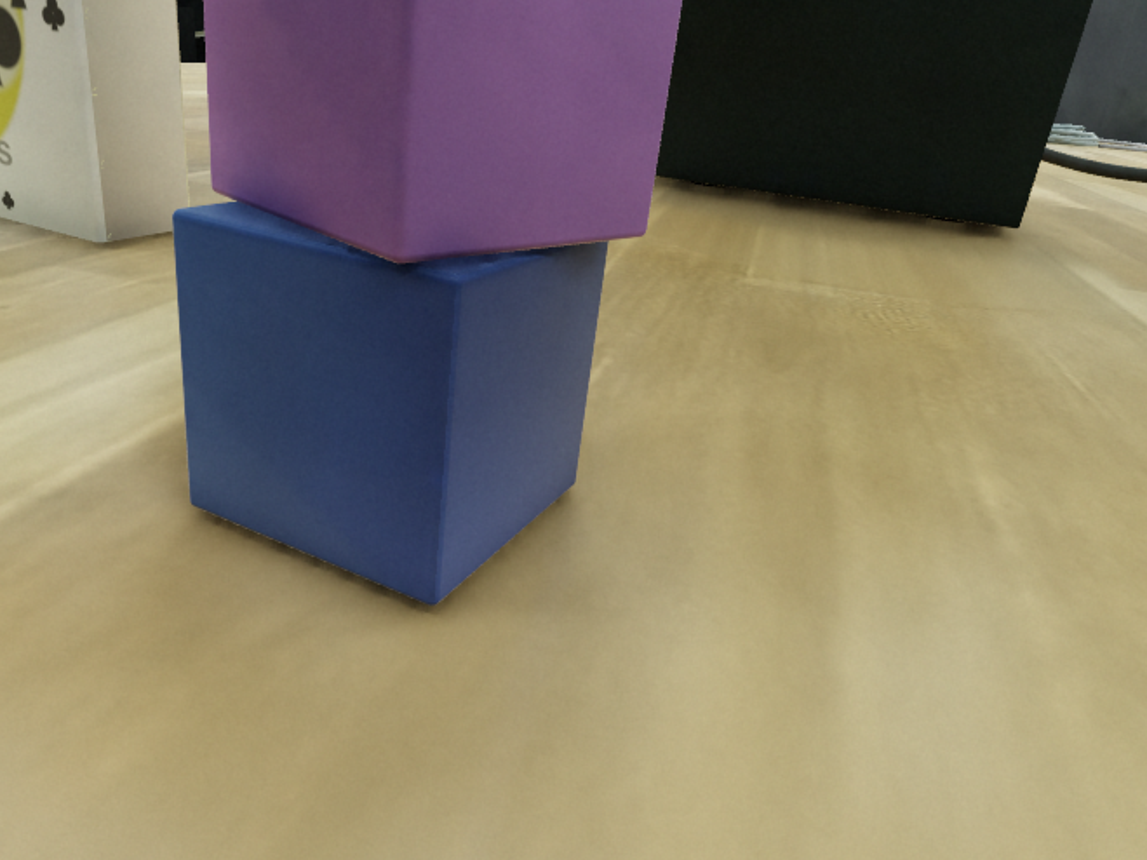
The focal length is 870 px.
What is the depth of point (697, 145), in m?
0.295
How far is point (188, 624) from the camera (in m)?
0.062
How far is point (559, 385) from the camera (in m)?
0.075
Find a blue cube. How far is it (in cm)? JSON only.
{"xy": [288, 368], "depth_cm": 6.4}
